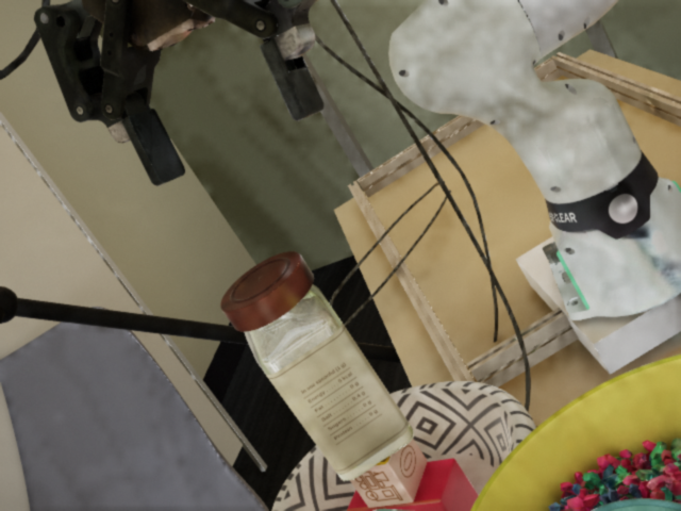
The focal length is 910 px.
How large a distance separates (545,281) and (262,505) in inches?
34.53

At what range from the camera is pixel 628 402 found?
38.3 centimetres

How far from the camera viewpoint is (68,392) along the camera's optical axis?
1963 millimetres

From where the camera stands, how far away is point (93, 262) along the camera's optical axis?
7.641ft

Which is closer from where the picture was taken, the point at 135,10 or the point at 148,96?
the point at 135,10

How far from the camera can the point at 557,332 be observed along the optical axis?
1.05m

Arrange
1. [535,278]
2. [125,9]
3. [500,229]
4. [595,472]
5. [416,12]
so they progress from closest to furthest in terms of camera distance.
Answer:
[595,472] → [125,9] → [416,12] → [535,278] → [500,229]

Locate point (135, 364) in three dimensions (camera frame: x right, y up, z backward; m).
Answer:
(-0.431, -0.230, -1.914)

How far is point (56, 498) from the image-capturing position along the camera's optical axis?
1945 mm

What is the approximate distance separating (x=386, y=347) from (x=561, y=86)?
1.732ft

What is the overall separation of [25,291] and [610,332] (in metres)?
1.53

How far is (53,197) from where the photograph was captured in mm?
2284

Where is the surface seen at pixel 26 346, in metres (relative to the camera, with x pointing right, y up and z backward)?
(-0.685, -0.198, -1.981)

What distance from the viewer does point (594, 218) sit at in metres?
0.93

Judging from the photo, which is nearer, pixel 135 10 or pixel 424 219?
pixel 135 10

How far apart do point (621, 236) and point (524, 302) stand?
282 millimetres

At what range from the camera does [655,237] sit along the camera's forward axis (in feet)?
3.08
